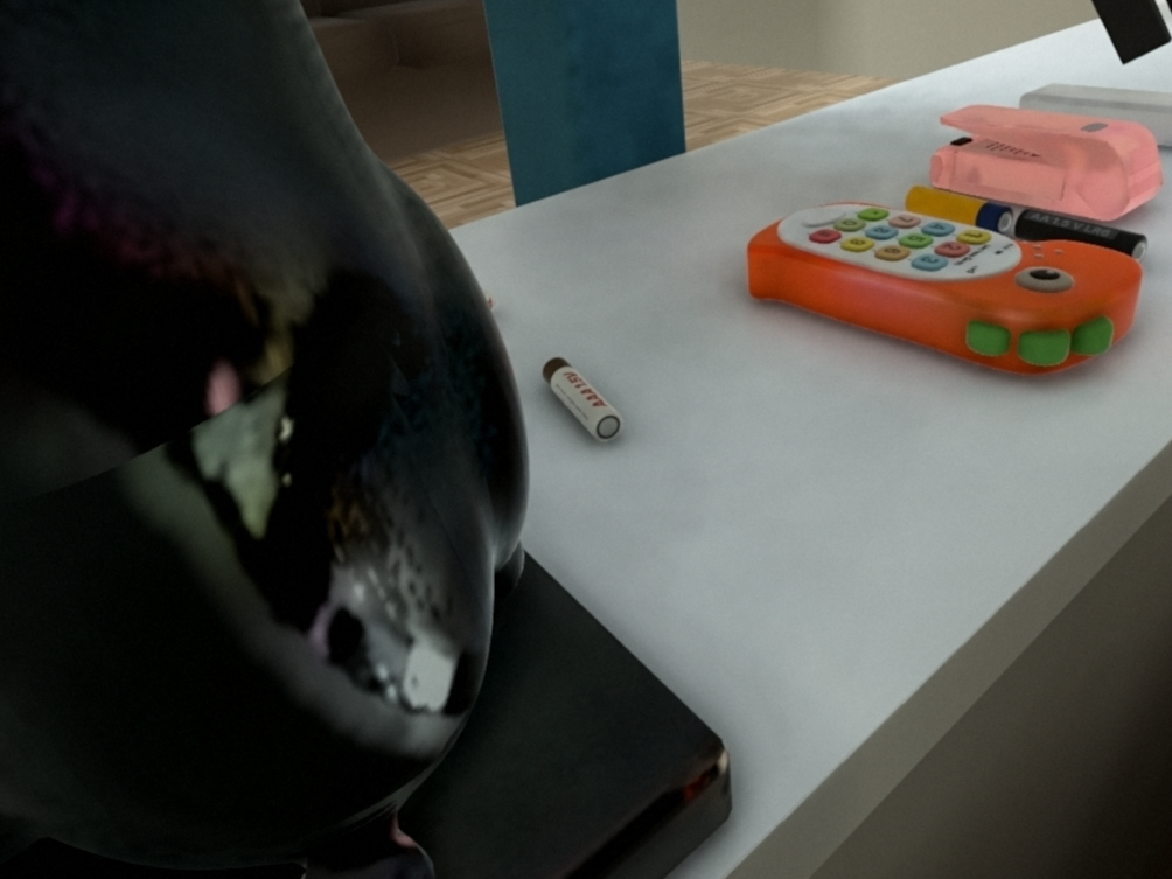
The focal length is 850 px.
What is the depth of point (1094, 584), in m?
0.26
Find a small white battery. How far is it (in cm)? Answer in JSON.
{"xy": [578, 402], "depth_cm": 26.6}
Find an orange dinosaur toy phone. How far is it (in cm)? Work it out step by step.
Pixel: (948, 283)
Endpoints: (747, 251), (1132, 323)
Apparent size = sqrt((1132 - 747)^2 + (323 - 251)^2) = 392 px
Real size: about 13.2 cm
Distance from the camera = focal length * real size / apparent size = 850 * 13.2 / 392 = 28.6 cm
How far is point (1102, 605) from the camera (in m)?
0.27
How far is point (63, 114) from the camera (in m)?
0.09
